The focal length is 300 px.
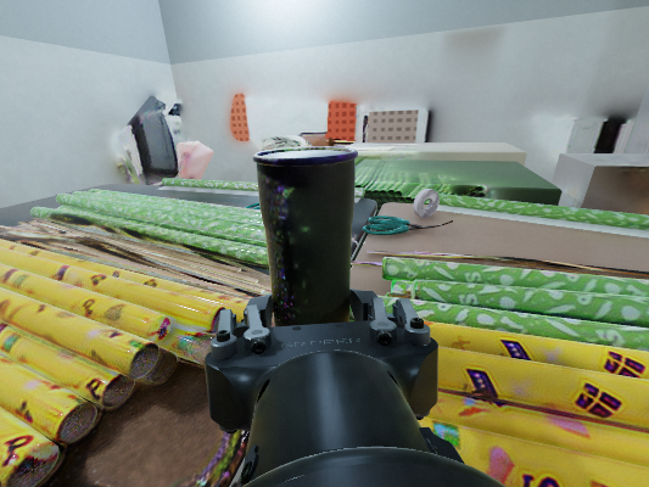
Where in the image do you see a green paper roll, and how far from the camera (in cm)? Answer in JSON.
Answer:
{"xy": [554, 214], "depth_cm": 62.0}

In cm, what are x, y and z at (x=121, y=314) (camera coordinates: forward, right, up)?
(26.5, -19.0, -6.6)

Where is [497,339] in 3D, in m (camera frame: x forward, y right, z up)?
(0.238, 0.132, -0.074)

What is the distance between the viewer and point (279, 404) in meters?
0.074

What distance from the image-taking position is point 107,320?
26.7cm

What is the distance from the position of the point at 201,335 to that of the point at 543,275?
14.15 inches

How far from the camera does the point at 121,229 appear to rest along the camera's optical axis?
0.561 metres

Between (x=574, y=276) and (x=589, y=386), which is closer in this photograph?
(x=589, y=386)

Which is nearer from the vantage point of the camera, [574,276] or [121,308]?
[121,308]

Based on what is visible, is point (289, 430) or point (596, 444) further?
point (596, 444)

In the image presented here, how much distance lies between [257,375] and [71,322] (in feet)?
0.848

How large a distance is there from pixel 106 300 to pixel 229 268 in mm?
163

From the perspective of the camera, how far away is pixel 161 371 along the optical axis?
0.250 metres

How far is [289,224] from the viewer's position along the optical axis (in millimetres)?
163

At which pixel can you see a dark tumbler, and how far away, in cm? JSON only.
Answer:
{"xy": [300, 214], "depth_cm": 15.9}

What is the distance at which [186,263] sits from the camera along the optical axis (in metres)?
0.440

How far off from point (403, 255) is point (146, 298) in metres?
0.361

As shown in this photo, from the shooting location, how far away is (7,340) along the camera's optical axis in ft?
0.889

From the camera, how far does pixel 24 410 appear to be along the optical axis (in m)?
0.208
